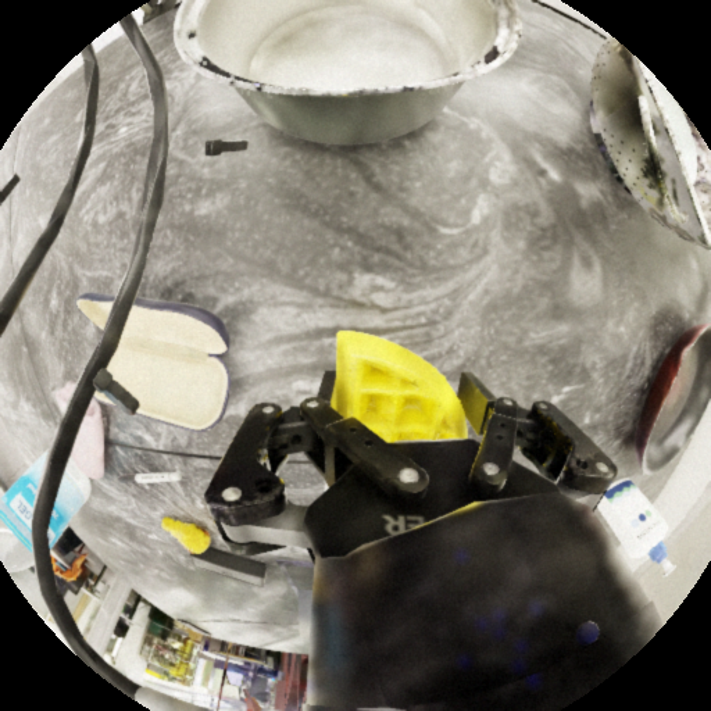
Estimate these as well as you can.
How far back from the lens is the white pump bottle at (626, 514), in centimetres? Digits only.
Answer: 24.4
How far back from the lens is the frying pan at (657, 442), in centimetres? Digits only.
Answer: 28.1
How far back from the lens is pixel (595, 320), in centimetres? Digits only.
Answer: 20.8
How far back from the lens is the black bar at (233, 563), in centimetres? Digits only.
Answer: 32.2
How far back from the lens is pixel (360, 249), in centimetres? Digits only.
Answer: 18.9
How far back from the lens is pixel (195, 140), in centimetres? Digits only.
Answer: 15.1
